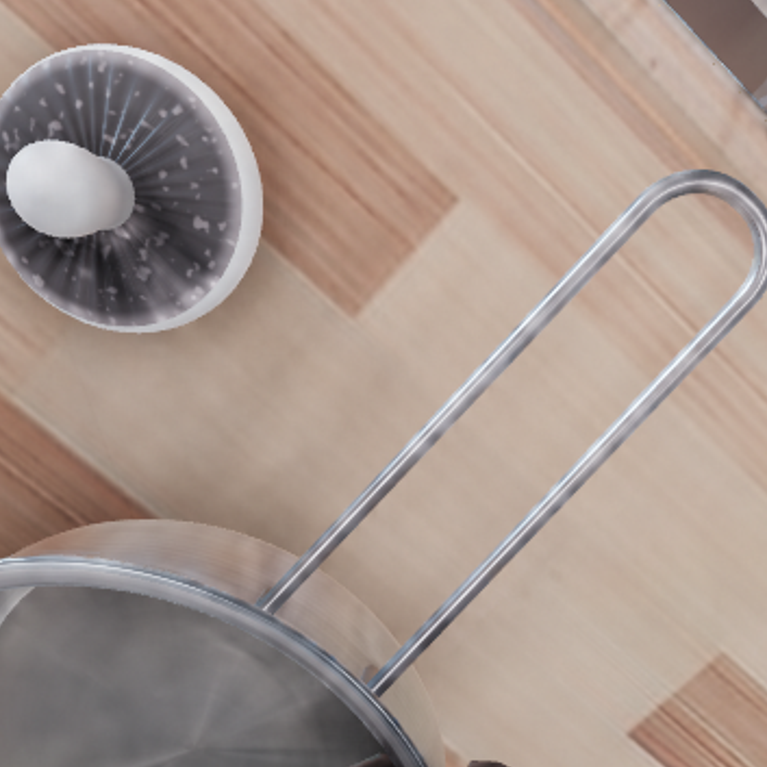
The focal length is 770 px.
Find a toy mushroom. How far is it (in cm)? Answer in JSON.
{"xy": [103, 190], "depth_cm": 11.0}
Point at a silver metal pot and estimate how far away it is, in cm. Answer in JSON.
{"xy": [151, 735], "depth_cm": 13.5}
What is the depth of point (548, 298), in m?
0.08
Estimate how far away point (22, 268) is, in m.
0.13
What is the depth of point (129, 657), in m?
0.13
